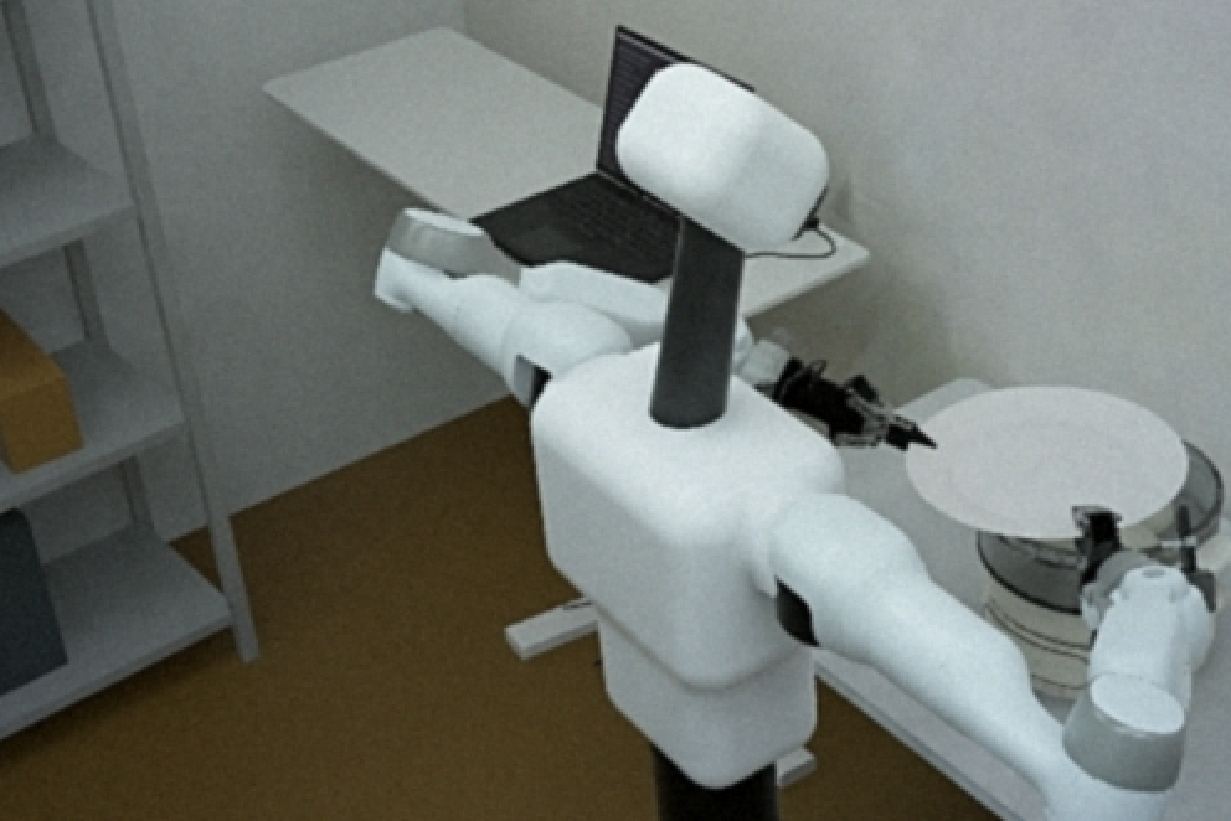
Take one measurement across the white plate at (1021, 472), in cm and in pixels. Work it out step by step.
Real span: about 31.7 cm
Edges: (906, 462), (1188, 462)
Span in pixels = 1188 - 906 = 282 px
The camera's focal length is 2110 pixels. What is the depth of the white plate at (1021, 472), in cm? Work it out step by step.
Distance = focal length * real span / span in pixels = 2110 * 31.7 / 282 = 237.2 cm
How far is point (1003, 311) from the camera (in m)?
3.128
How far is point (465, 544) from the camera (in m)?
4.185
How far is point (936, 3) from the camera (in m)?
3.007
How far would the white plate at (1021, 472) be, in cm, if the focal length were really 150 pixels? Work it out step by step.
Distance = focal length * real span / span in pixels = 150 * 31.7 / 282 = 16.9 cm
